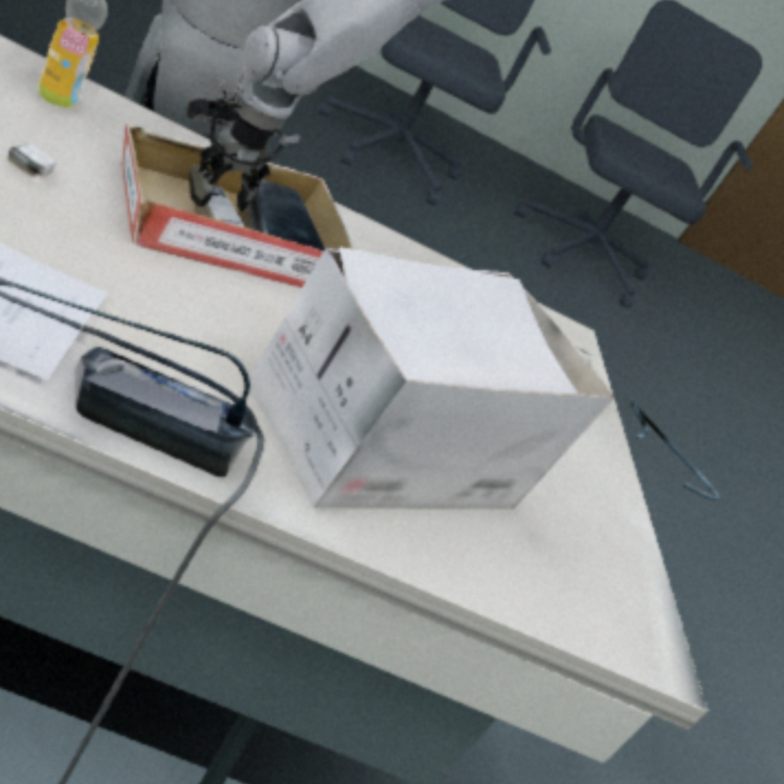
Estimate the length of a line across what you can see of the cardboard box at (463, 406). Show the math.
Real size ≈ 42.1 cm
Edges: (257, 364), (583, 431)
Size in the image = √((583 - 257)² + (431 - 364)²) = 333 px
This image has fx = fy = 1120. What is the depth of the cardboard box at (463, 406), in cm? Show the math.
Depth = focal length × real size / size in the image = 1120 × 42.1 / 333 = 141.6 cm
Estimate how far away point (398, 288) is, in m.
1.349
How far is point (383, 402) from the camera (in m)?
1.225
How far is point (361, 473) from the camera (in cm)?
130.1
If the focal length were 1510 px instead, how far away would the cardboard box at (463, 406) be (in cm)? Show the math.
Depth = focal length × real size / size in the image = 1510 × 42.1 / 333 = 190.9 cm
